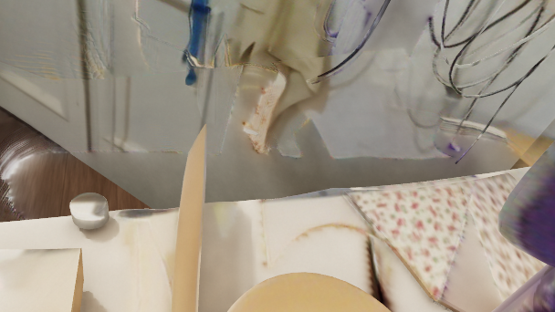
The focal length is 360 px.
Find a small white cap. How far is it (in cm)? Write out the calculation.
Pixel: (82, 208)
Edges: (86, 192), (93, 228)
Span in pixels = sqrt((93 - 86)^2 + (228 - 192)^2) = 37 px
Actual span: about 2.6 cm
Depth = focal length * actual span / span in pixels = 360 * 2.6 / 37 = 25.3 cm
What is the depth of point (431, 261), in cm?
31.2
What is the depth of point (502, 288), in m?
0.311
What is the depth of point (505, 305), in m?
0.179
